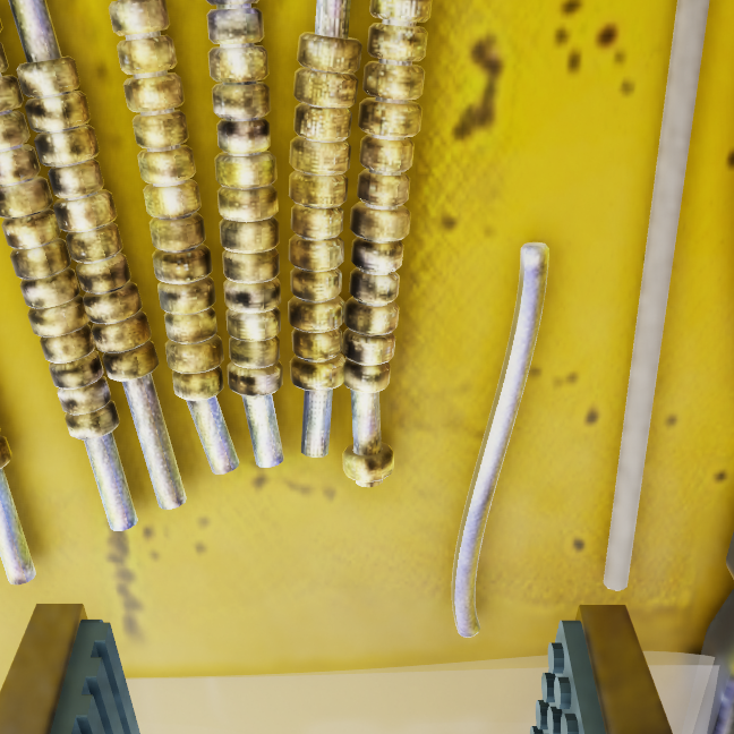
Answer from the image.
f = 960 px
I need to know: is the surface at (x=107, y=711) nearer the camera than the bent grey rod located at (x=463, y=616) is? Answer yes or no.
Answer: yes
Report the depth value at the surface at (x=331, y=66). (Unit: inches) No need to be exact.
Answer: Estimated at 4 inches.
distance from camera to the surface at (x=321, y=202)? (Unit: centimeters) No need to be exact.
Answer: Around 11 centimeters.
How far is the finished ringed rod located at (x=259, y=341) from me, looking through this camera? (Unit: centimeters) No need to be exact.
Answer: I'd estimate 12 centimeters.
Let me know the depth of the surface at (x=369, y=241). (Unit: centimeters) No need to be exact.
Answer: Close to 11 centimeters.
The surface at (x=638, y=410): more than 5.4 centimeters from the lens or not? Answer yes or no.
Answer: yes
